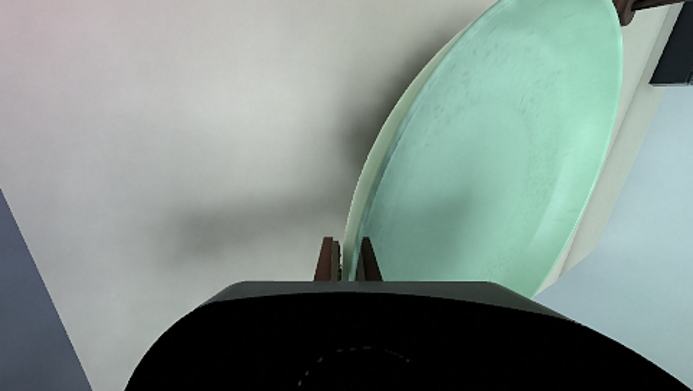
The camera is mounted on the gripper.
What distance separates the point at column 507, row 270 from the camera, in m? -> 0.190 metres.
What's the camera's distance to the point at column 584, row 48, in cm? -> 12.3 centimetres.
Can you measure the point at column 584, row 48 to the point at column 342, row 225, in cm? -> 14.9 centimetres.
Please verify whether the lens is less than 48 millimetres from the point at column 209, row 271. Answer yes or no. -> No.
